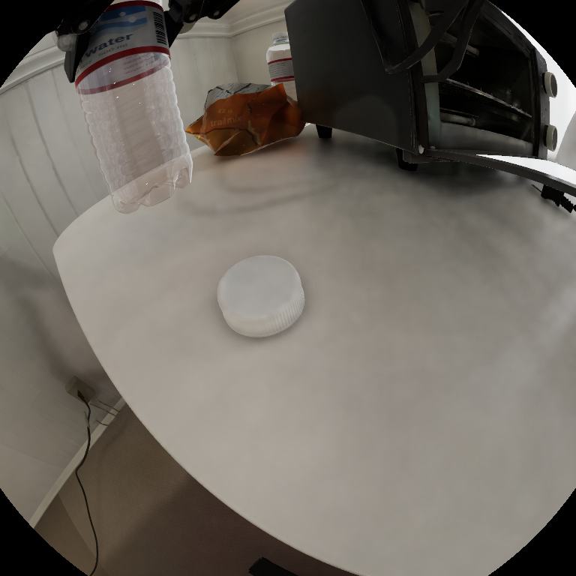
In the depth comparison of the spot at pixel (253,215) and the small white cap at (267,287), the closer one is the small white cap at (267,287).
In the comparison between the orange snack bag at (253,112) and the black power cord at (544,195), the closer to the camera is the black power cord.
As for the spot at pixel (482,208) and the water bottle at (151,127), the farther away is the spot at pixel (482,208).
